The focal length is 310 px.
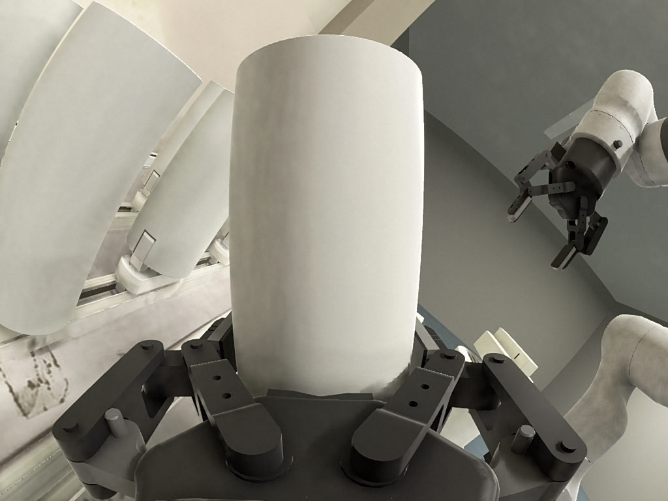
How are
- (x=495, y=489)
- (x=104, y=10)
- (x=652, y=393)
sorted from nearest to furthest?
(x=495, y=489) → (x=104, y=10) → (x=652, y=393)

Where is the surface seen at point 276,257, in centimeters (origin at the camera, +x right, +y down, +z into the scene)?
(-1.7, 0.2, 8.8)

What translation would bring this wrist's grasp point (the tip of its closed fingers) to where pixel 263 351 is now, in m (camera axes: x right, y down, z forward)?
(-0.018, -0.007, -0.056)

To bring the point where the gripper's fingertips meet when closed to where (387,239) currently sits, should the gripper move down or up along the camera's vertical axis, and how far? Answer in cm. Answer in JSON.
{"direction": "up", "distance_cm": 4.3}

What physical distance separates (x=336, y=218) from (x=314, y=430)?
0.056 meters

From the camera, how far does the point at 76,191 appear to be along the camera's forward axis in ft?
0.318

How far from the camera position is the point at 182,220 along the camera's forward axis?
9.15 inches

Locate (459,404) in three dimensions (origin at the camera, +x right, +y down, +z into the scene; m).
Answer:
(0.047, 0.057, 0.098)

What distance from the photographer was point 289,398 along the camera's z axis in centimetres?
8.0

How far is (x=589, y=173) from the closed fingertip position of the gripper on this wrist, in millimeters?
367

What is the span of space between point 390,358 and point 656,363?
0.487 m

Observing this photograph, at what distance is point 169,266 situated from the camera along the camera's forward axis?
244 mm

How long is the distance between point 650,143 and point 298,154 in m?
0.480

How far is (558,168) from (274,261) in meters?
0.387

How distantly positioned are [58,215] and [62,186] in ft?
0.045

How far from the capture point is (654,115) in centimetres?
24.9

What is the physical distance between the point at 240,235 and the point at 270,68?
54 millimetres

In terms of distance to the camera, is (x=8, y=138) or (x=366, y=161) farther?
(x=8, y=138)

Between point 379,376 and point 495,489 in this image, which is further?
point 379,376

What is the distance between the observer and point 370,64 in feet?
0.263

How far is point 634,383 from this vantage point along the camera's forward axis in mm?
295

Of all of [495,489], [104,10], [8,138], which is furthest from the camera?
[8,138]

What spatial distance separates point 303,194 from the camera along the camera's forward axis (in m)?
0.084

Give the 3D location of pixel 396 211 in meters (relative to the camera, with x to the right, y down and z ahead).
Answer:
(0.019, -0.012, 0.091)

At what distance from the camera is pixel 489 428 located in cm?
8.5

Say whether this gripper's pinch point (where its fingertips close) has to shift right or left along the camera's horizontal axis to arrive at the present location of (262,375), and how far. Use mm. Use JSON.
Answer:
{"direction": "left", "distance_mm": 19}
